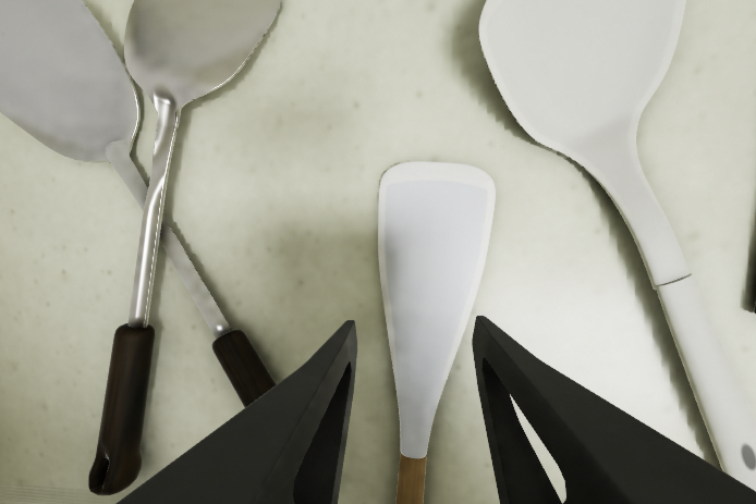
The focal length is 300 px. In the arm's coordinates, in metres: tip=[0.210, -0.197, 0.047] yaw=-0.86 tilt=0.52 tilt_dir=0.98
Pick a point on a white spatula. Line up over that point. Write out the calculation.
White spatula: pixel (437, 278)
Spot straight below the gripper: (428, 297)
Offset right in the image ≈ 0.005 m
Offset up in the image ≈ 0.012 m
Image right, in the arm's axes = (cos(yaw), sin(yaw)) = (cos(-0.86), sin(-0.86)) = (0.652, -0.758)
Image up, in the arm's axes = (-sin(yaw), cos(yaw)) = (0.758, 0.652)
Move = offset right × image right + offset up × image up = 0.005 × (0.652, -0.758) + 0.012 × (0.758, 0.652) = (0.012, 0.004) m
New position = tip + move = (0.210, -0.197) + (0.012, 0.004) = (0.222, -0.193) m
Distance to move = √(0.012² + 0.004²) = 0.013 m
Lined up before moving (within 0.02 m)? 0.013 < 0.02, so yes
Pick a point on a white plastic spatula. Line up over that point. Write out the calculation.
White plastic spatula: pixel (547, 49)
Spot straight below the gripper: (428, 297)
Offset right in the image ≈ 0.060 m
Offset up in the image ≈ 0.128 m
Image right, in the arm's axes = (cos(yaw), sin(yaw)) = (cos(-0.86), sin(-0.86)) = (0.652, -0.758)
Image up, in the arm's axes = (-sin(yaw), cos(yaw)) = (0.758, 0.652)
Move = offset right × image right + offset up × image up = 0.060 × (0.652, -0.758) + 0.128 × (0.758, 0.652) = (0.136, 0.038) m
New position = tip + move = (0.210, -0.197) + (0.136, 0.038) = (0.346, -0.159) m
Distance to move = √(0.136² + 0.038²) = 0.141 m
Lined up before moving (within 0.02 m)? 0.141 ≥ 0.02, so no
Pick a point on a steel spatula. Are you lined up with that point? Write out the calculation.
Steel spatula: pixel (203, 7)
Spot straight below the gripper: (428, 297)
Offset right in the image ≈ -0.139 m
Offset up in the image ≈ 0.179 m
Image right, in the arm's axes = (cos(yaw), sin(yaw)) = (cos(-0.86), sin(-0.86)) = (0.652, -0.758)
Image up, in the arm's axes = (-sin(yaw), cos(yaw)) = (0.758, 0.652)
Move = offset right × image right + offset up × image up = -0.139 × (0.652, -0.758) + 0.179 × (0.758, 0.652) = (0.045, 0.222) m
New position = tip + move = (0.210, -0.197) + (0.045, 0.222) = (0.255, 0.025) m
Distance to move = √(0.045² + 0.222²) = 0.227 m
Lined up (within 0.02 m)? 0.227 ≥ 0.02, so no
